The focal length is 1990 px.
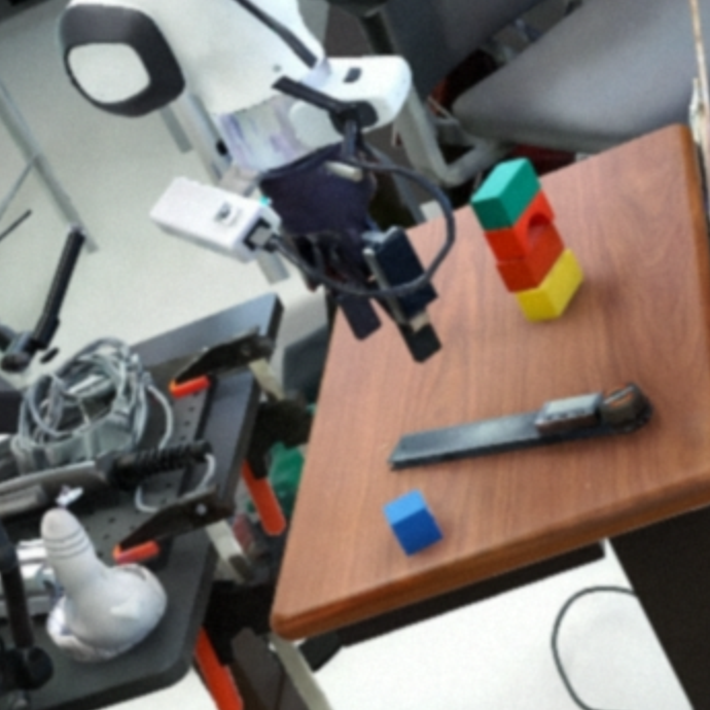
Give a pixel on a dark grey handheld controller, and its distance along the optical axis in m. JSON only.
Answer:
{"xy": [120, 435], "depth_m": 1.753}

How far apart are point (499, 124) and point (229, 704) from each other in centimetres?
117.2

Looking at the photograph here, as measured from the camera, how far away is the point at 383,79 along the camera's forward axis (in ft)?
4.276

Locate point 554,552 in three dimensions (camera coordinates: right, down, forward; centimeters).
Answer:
(13.6, 13.4, 135.7)

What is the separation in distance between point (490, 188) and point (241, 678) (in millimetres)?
510

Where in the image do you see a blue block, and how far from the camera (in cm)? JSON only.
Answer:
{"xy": [408, 513], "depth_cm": 139.1}

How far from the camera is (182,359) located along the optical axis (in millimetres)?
1883

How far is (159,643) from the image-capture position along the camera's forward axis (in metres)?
1.493

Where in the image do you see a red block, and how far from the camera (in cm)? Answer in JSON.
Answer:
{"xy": [517, 280], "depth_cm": 160.2}

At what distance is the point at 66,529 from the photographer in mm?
1460

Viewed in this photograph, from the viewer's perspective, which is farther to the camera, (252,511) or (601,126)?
(252,511)

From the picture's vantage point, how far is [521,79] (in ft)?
8.774

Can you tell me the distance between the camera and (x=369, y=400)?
1.638 metres

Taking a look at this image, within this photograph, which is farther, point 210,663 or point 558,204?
point 558,204

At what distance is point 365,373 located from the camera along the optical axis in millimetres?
1684

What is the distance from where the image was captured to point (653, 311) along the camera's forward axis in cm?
154.3

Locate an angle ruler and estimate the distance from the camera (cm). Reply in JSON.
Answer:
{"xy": [554, 420], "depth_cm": 142.7}

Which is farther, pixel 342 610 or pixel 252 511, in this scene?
pixel 252 511

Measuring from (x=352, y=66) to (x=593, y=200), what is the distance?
49.4 cm

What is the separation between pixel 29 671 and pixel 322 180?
42.6 centimetres

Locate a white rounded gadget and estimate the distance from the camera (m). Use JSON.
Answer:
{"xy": [87, 614], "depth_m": 1.483}

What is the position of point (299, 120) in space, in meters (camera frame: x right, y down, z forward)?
(-0.036, -0.153, 1.297)
